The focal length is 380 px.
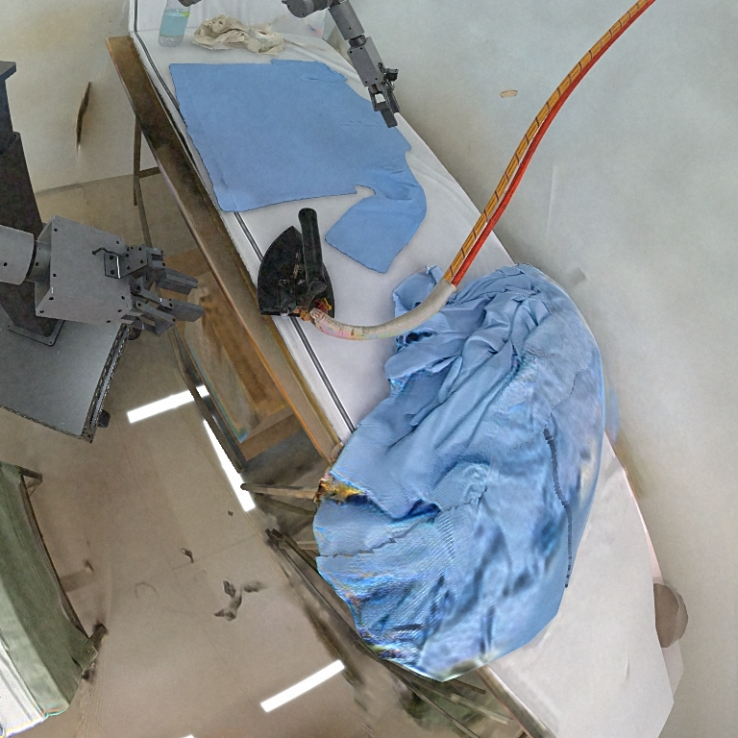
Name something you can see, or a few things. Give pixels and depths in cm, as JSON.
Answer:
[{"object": "light blue cloth", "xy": [252, 165], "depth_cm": 70.3}, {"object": "black iron", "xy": [296, 267], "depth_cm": 58.7}, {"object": "hose", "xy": [581, 69], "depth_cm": 42.4}]

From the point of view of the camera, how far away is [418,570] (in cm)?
53.6

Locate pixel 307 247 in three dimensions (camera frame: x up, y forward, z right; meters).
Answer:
(0.192, 0.573, -0.098)

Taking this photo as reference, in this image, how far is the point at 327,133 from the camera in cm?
85.7

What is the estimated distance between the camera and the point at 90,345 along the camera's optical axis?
0.828 metres

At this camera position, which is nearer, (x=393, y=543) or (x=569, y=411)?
(x=393, y=543)

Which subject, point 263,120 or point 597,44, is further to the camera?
point 263,120

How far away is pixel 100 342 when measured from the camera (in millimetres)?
844

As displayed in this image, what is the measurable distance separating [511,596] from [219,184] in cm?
95.2

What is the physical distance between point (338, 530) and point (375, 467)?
141mm

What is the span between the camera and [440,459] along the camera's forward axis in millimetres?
559

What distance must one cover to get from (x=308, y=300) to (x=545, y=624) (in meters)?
0.835

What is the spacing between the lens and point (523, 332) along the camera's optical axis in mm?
719

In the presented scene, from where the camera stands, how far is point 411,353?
67.1cm

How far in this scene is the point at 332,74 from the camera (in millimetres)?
998

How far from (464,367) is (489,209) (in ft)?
0.886

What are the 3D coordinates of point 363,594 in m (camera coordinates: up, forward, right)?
(-0.399, 0.589, -0.009)

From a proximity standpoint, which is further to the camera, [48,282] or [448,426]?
[448,426]
